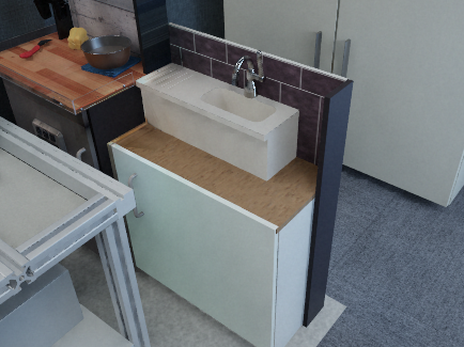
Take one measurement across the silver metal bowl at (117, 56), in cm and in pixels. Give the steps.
True size ≈ 10.7 cm
Edge pixels: (83, 52), (130, 52)
Size in the image = 130 − 83 = 47 px
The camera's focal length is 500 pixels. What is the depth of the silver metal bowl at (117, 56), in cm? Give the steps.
Depth = focal length × true size ÷ size in the image = 500 × 10.7 ÷ 47 = 113.8 cm
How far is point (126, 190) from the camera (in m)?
0.847
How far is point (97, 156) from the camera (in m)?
1.169
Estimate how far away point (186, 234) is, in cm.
114.3
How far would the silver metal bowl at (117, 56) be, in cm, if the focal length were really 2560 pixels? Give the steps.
Depth = focal length × true size ÷ size in the image = 2560 × 10.7 ÷ 47 = 582.8 cm
